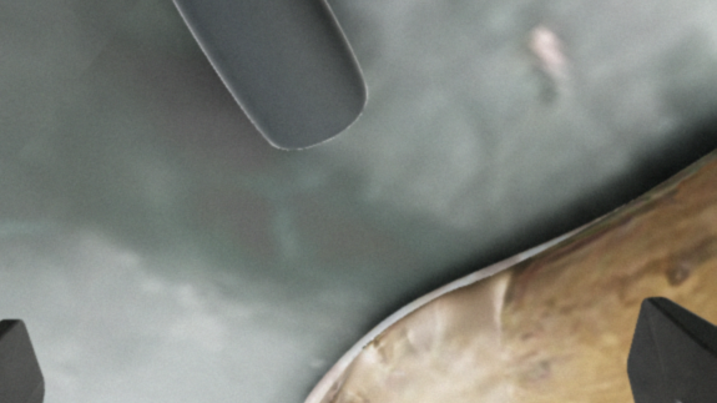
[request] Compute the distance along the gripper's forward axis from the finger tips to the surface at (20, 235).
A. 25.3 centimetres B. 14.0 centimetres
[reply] B
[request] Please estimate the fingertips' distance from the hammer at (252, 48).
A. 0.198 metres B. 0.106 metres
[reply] B
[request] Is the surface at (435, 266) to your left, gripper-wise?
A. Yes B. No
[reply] B
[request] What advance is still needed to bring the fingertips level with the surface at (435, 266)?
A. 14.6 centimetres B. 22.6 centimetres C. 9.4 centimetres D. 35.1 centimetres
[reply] A
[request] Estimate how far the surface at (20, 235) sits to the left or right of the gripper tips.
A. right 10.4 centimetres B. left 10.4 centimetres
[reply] B
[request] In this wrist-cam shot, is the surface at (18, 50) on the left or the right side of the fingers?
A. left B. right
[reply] A
